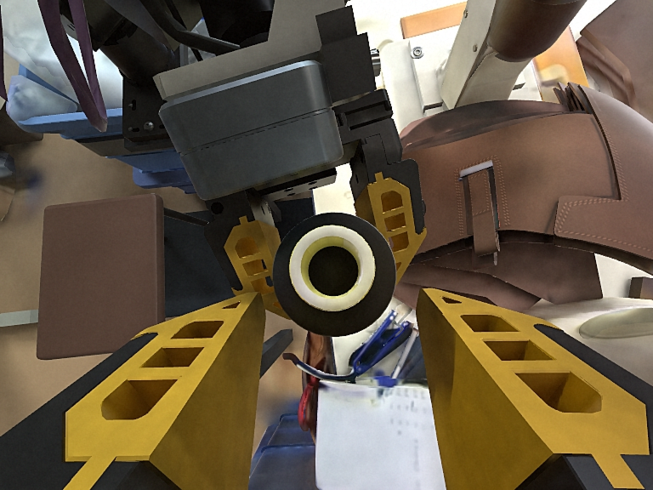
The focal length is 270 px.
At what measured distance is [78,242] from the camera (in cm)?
61.7

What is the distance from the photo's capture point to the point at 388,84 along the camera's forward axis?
13.76 inches

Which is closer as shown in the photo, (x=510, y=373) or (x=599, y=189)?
(x=510, y=373)

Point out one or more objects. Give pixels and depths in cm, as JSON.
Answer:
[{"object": "black thread cone", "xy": [315, 273], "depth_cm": 7.4}, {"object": "blue thread snips", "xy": [376, 343], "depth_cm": 29.6}]

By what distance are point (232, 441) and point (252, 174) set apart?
0.066 metres

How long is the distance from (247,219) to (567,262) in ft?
0.893

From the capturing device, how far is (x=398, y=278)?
14.9 centimetres

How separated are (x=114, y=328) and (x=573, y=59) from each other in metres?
0.903

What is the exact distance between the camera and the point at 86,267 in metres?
0.607

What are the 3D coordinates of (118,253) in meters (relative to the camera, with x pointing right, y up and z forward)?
(-0.477, -0.019, 0.610)

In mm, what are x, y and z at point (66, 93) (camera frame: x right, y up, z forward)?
(-526, 308, 538)

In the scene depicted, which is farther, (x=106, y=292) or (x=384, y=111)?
(x=106, y=292)

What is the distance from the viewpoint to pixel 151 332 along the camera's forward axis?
71mm

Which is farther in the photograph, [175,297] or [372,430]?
[175,297]

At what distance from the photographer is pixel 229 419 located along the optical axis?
0.064 metres

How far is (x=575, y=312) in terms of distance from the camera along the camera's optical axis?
8.03 inches

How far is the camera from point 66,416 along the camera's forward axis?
0.147 feet

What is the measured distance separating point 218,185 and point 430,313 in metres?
0.073
